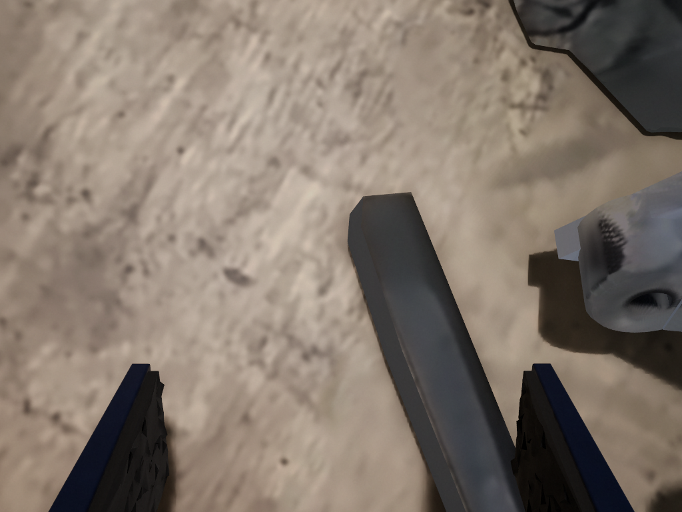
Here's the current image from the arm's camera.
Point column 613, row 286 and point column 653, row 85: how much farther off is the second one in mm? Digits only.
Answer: 51
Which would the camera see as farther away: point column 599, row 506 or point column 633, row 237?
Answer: point column 633, row 237
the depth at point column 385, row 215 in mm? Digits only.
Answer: 221
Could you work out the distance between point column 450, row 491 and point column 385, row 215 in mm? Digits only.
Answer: 78
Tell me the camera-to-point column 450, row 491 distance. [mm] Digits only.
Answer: 218
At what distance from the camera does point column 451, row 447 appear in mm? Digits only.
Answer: 213
